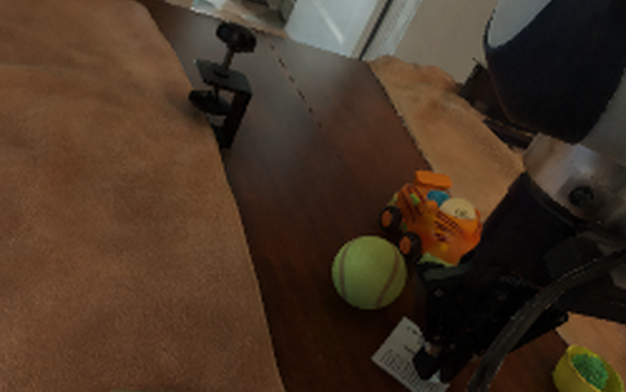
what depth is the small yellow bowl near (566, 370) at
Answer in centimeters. 57.7
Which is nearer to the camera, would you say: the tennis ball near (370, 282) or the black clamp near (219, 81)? tennis ball
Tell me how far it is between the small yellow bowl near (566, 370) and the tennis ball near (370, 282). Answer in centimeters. 20.7
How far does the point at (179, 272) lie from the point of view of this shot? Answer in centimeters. 49.1
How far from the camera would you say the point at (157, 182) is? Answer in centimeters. 57.6
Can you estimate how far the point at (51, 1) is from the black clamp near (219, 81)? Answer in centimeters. 29.1
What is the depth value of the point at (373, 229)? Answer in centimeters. 69.0
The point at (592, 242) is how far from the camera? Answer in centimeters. 34.8
